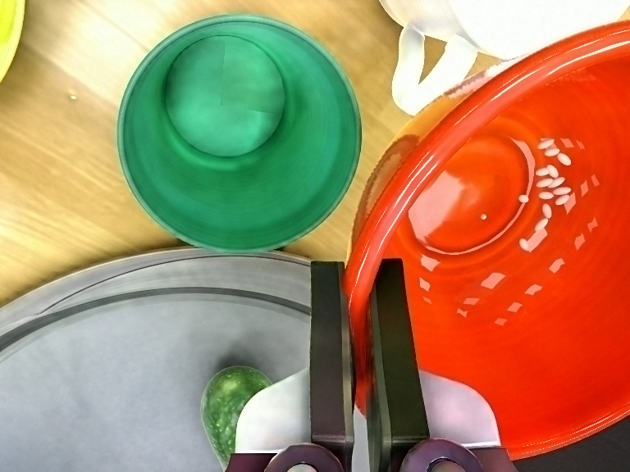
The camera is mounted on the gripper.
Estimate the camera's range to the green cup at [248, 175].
8.6 inches.
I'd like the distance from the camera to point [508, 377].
5.9 inches.
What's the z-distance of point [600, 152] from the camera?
5.6 inches.
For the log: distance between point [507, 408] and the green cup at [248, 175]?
5.4 inches.
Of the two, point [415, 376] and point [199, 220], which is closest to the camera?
Point [415, 376].
